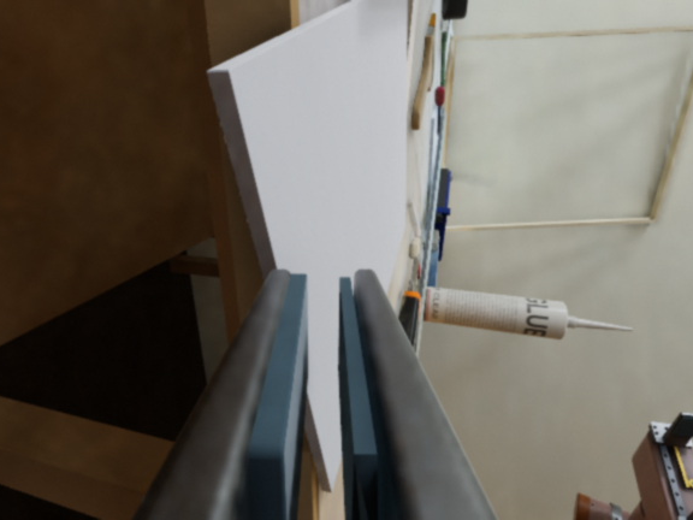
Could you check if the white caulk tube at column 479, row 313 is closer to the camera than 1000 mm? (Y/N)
Y
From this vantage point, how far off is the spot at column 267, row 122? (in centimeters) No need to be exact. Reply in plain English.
The spot at column 267, row 122 has a depth from the camera of 8 cm.
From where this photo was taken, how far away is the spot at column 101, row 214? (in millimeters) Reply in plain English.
The z-distance from the camera to the spot at column 101, row 214 is 813 mm.
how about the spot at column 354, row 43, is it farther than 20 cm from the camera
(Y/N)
N
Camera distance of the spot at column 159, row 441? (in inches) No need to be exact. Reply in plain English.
Looking through the camera, the spot at column 159, row 441 is about 16 in away.
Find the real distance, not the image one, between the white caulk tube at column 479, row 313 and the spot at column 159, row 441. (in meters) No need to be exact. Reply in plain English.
Going straight from the white caulk tube at column 479, row 313 to the spot at column 159, row 441 covers 0.46 m.
